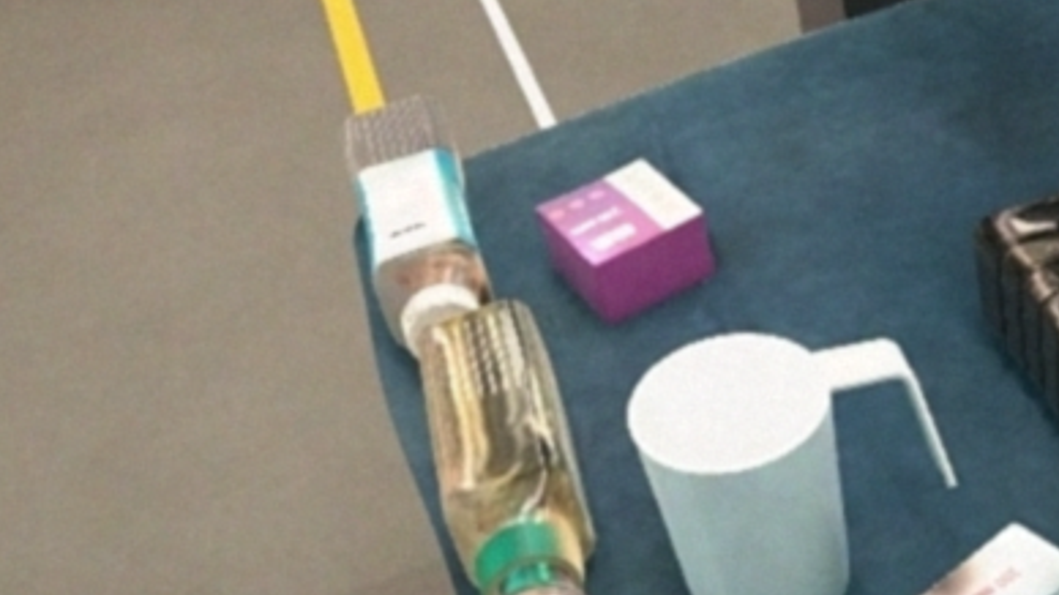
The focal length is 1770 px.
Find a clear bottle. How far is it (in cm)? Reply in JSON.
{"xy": [479, 380], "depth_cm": 80.1}
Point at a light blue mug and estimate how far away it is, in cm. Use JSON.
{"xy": [776, 511], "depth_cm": 66.9}
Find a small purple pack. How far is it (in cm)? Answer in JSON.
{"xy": [640, 252], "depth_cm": 89.2}
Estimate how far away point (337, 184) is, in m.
2.50
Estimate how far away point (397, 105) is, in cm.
101.8
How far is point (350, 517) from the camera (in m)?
1.93
